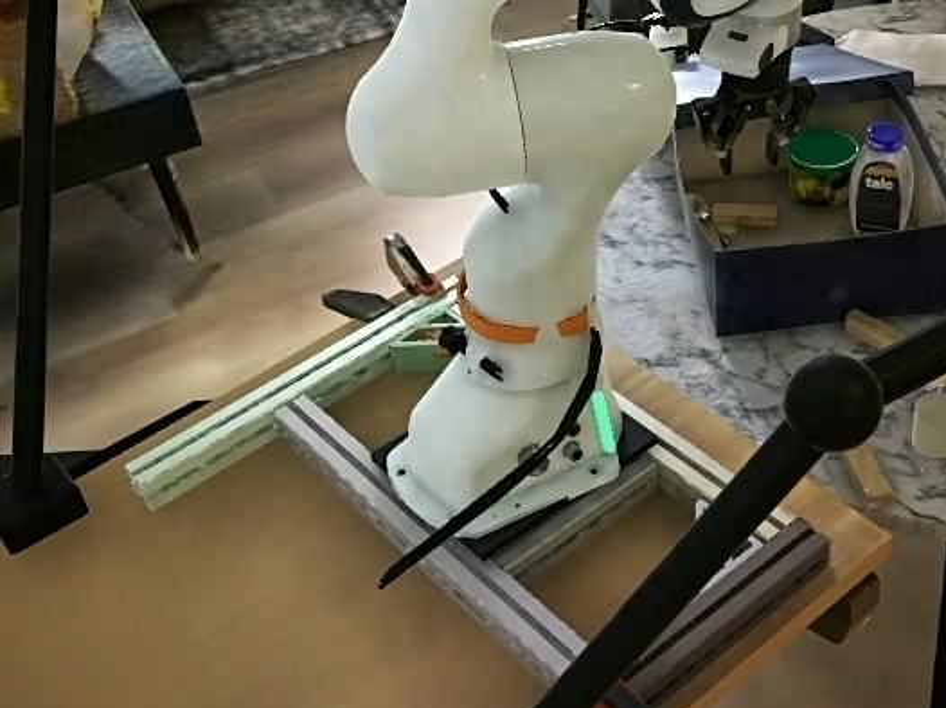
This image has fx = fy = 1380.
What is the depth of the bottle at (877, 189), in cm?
152.9
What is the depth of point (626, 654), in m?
0.793
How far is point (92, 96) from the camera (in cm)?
270.5
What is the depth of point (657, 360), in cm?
149.3
